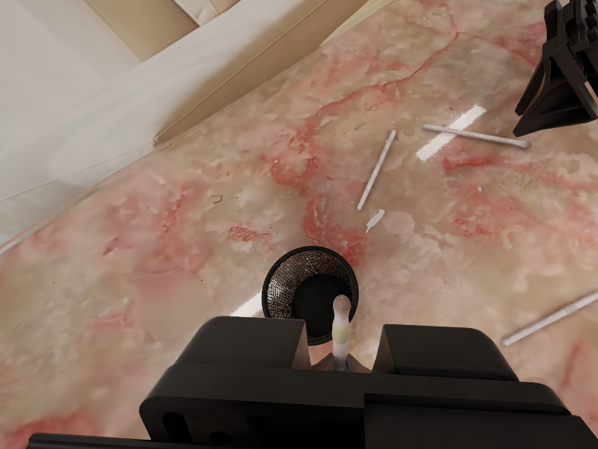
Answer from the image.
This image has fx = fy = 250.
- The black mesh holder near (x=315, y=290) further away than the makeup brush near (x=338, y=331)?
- Yes
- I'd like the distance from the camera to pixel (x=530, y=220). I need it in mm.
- 283 millimetres
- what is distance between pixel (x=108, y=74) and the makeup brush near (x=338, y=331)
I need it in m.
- 0.430 metres
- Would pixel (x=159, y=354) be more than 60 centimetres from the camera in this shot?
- No
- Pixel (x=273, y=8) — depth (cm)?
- 40.8 centimetres
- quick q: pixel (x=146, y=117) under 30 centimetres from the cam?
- No
